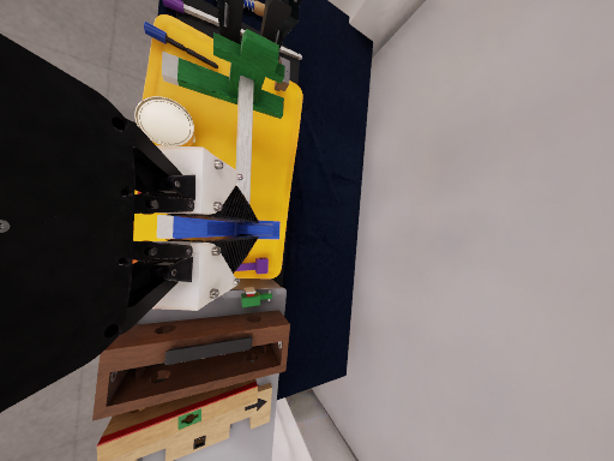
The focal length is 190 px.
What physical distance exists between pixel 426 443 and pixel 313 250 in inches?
22.61

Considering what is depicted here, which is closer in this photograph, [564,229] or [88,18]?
[564,229]

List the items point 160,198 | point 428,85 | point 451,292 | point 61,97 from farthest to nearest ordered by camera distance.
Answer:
point 428,85
point 451,292
point 160,198
point 61,97

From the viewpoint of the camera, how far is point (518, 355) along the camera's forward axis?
343 millimetres

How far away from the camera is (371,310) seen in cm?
65.7

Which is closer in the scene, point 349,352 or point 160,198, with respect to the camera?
point 160,198

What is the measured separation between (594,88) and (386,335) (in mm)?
662

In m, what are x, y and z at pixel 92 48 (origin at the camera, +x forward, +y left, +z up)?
(0.883, 1.018, 0.864)

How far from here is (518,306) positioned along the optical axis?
1.135 ft

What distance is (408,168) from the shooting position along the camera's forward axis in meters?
0.557

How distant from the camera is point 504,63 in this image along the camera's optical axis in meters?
0.378

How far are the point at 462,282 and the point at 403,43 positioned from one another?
2.412 ft

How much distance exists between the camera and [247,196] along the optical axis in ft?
0.866

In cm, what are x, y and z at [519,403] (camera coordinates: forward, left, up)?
(33.9, -38.9, -31.7)

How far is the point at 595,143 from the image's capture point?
28.2cm

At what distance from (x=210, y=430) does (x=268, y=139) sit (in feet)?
1.871

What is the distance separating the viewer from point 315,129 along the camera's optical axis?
0.580 metres
